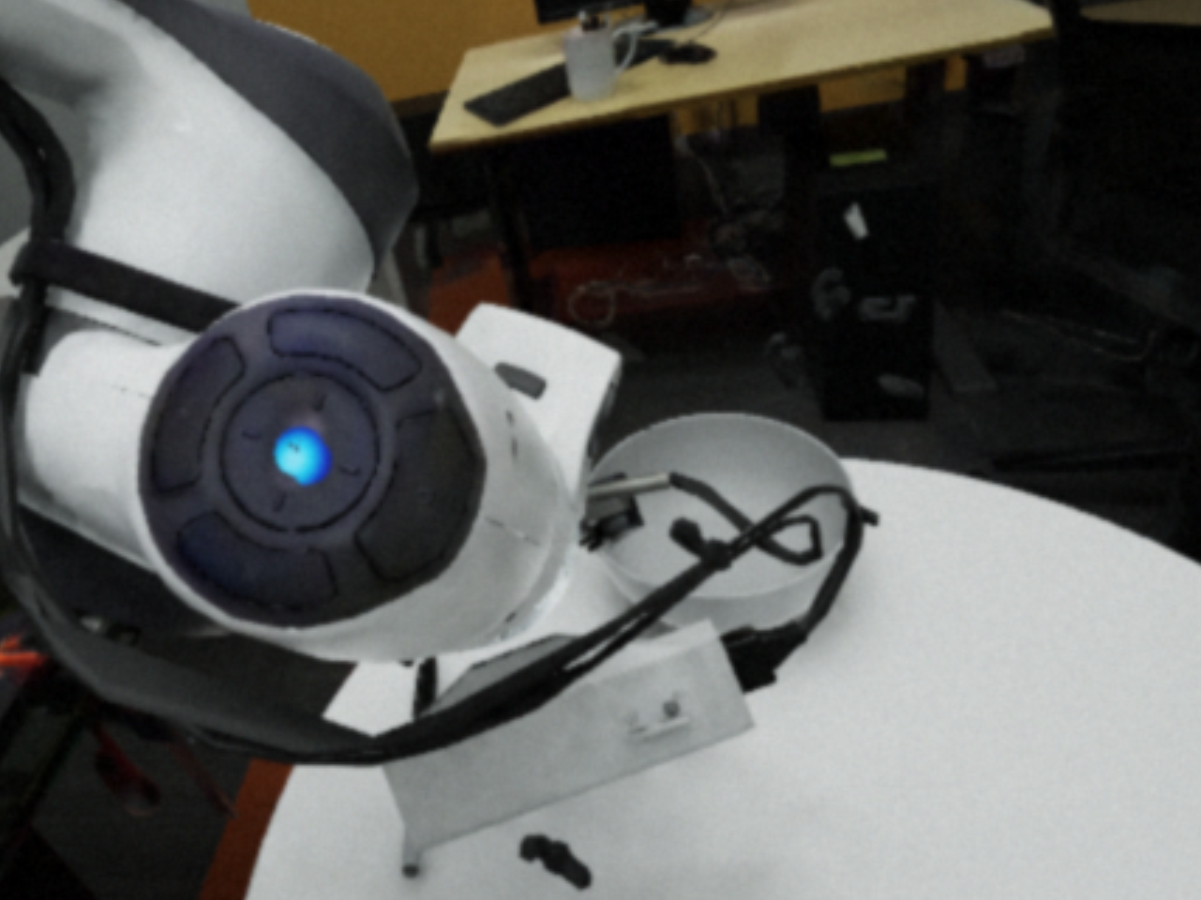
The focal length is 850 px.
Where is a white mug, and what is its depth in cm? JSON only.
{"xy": [594, 54], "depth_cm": 151.2}
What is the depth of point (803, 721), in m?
0.478
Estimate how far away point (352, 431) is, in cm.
17.1
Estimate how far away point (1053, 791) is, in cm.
42.0
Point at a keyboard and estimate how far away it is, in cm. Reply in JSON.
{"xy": [532, 94], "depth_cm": 163.4}
